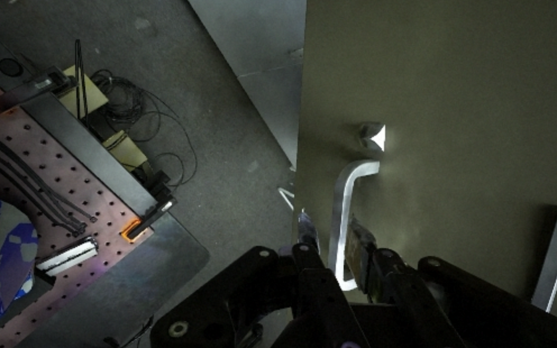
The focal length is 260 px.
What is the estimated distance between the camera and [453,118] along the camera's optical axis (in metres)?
0.137

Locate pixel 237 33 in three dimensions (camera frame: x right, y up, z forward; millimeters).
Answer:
(-138, 474, 883)

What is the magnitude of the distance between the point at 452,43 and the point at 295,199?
0.177 meters

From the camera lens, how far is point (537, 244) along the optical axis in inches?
4.47

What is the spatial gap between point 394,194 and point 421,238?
0.030 meters

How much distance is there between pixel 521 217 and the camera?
0.385 feet

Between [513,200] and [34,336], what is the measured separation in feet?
2.126

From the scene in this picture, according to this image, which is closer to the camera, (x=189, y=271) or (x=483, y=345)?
(x=483, y=345)

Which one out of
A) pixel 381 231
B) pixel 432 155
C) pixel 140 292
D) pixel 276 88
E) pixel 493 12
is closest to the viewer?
pixel 493 12

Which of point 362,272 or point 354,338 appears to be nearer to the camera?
point 354,338

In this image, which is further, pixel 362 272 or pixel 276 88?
pixel 276 88

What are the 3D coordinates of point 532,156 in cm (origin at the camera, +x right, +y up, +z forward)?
(10.8, 0.7, 11.2)

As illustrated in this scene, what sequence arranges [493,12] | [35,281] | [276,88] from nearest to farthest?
[493,12] → [35,281] → [276,88]

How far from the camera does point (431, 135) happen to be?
147 millimetres

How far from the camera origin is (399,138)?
165 mm

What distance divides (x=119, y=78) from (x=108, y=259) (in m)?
0.822

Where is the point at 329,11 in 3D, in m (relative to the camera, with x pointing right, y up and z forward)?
(0.040, 0.128, 0.207)

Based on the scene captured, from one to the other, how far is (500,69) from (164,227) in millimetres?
520

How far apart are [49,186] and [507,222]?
0.518 metres

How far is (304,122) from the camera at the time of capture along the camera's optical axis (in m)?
0.245

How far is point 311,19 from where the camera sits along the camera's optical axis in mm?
225

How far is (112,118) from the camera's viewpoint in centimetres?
102.1

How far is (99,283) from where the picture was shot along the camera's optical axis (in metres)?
0.464
